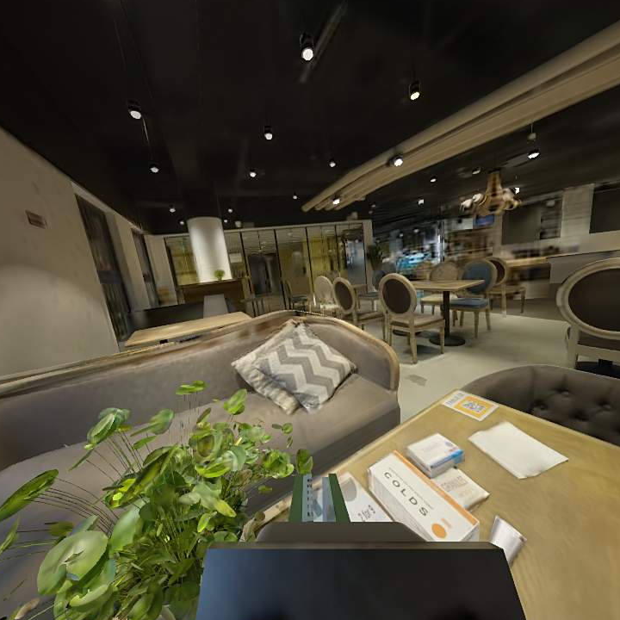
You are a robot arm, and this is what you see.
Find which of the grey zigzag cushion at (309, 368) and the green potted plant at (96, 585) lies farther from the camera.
The grey zigzag cushion.
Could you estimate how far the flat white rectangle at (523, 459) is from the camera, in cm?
45.6 cm.
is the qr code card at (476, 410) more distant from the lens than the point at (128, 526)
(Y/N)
Y.
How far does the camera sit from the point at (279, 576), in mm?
18 mm.
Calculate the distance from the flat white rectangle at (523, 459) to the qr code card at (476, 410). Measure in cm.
16.8 cm.
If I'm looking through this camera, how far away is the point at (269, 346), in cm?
127.8 cm.
